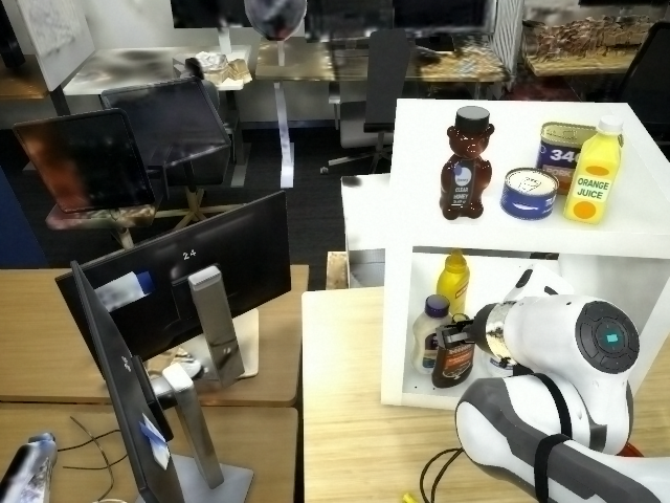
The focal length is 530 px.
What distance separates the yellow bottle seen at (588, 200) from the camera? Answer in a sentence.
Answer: As far as I can tell, the yellow bottle seen at (588, 200) is 65.3 centimeters from the camera.
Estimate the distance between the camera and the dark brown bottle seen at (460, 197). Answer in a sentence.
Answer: The dark brown bottle seen at (460, 197) appears at a camera distance of 67.2 centimeters.
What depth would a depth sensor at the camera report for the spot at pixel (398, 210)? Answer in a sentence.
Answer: The distance between the camera and the spot at pixel (398, 210) comes out to 71.0 centimeters.
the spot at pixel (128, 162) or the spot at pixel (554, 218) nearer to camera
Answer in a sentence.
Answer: Of the spot at pixel (128, 162) and the spot at pixel (554, 218), the camera is closer to the spot at pixel (554, 218).
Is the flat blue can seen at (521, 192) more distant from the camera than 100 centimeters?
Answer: No.
